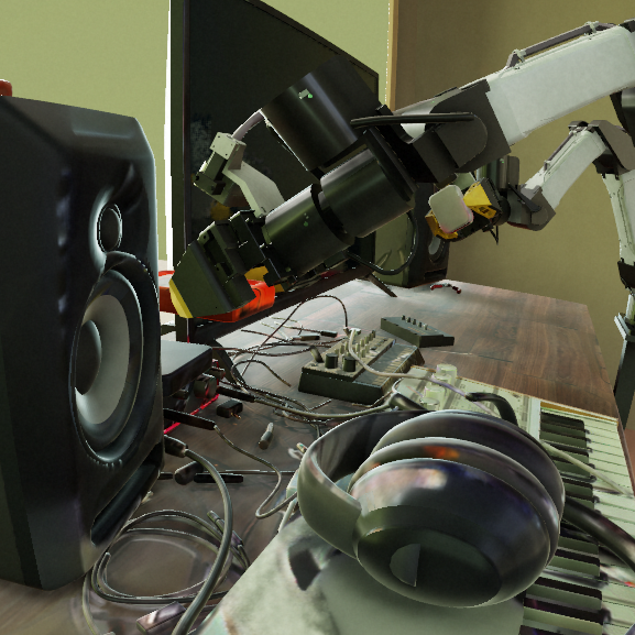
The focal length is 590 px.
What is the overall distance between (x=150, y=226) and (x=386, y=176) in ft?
0.547

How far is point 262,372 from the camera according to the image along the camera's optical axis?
0.720 m

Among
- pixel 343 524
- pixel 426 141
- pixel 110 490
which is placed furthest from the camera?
pixel 426 141

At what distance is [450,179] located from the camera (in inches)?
36.26

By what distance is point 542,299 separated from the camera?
1411 millimetres

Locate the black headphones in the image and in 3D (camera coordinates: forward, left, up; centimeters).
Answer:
(471, 505), at (22.7, -6.4, -7.5)

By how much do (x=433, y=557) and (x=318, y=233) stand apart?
27.1cm

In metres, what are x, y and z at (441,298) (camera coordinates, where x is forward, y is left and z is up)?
(1.283, -0.273, 0.045)

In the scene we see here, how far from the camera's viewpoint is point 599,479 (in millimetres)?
409

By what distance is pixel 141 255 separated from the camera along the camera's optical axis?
1.175 ft

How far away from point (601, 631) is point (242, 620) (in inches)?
7.06

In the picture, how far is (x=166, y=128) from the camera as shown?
64.4 cm

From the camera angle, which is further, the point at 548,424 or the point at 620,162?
the point at 620,162

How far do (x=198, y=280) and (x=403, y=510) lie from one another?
26.2cm

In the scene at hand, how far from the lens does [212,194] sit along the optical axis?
0.468m

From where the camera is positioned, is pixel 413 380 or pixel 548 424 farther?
pixel 413 380

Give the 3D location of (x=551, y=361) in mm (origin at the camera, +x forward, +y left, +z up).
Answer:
(872, -366, -59)

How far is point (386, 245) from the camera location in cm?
134.9
